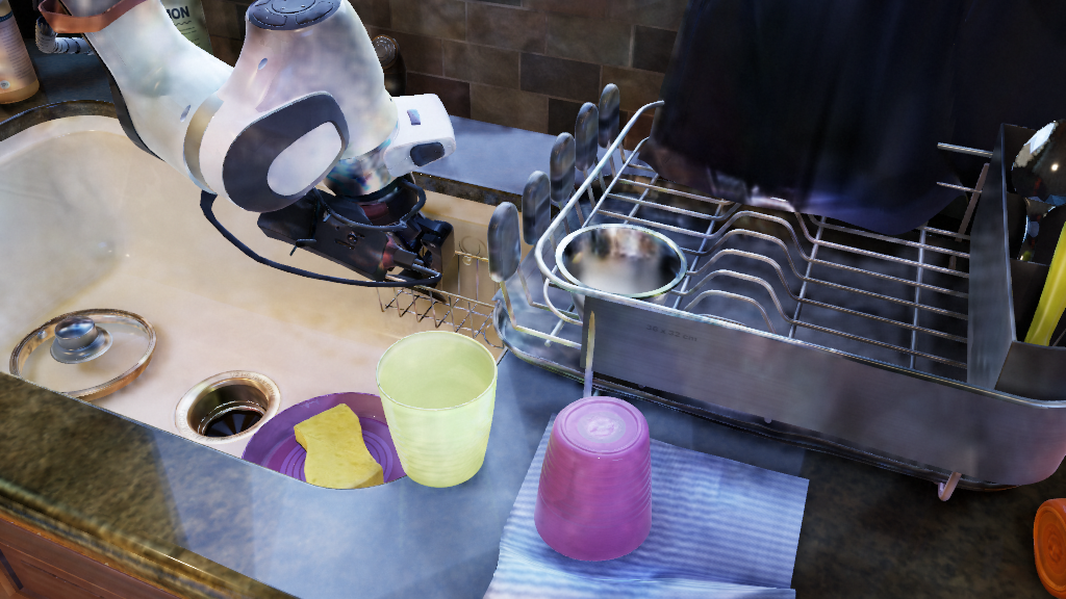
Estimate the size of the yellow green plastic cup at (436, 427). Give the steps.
Physical size ~ 10.5 cm
Edge pixels: (436, 330), (436, 487)
Size in pixels = 487 - 330 = 157 px
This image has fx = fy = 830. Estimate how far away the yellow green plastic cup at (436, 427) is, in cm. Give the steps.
Depth = focal length * physical size / size in pixels = 830 * 10.5 / 157 = 55.5 cm
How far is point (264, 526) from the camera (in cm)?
53.8
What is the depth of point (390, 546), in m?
0.528
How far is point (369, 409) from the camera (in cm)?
92.3
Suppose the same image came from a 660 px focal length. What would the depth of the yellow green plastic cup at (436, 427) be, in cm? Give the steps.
Depth = focal length * physical size / size in pixels = 660 * 10.5 / 157 = 44.1 cm
